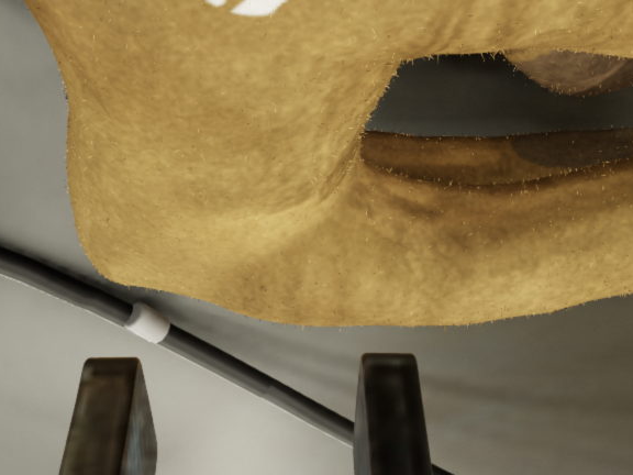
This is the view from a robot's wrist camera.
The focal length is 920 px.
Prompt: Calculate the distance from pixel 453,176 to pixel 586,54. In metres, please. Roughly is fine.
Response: Roughly 0.04 m.

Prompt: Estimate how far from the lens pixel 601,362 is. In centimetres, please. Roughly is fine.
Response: Roughly 29 cm.

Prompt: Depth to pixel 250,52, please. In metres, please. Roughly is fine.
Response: Roughly 0.12 m.

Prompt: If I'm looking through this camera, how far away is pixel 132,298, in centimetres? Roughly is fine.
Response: Roughly 26 cm.

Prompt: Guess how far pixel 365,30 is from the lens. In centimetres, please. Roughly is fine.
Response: Roughly 11 cm.

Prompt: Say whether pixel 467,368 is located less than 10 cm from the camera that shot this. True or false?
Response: False.

